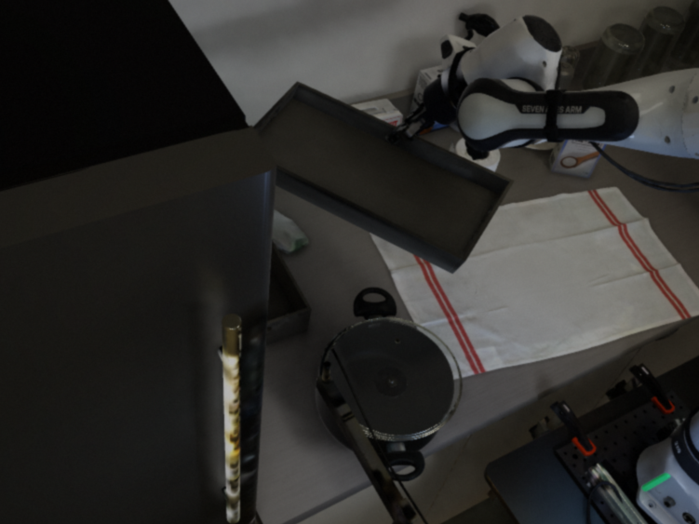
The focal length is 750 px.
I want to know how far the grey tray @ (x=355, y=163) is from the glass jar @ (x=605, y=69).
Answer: ~3.3 feet
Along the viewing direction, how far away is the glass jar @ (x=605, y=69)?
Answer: ~6.5 feet
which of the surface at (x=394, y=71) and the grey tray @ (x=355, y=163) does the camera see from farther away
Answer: the surface at (x=394, y=71)
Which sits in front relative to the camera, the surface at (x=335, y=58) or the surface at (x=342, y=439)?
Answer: the surface at (x=342, y=439)
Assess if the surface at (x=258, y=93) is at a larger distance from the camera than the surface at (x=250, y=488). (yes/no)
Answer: yes
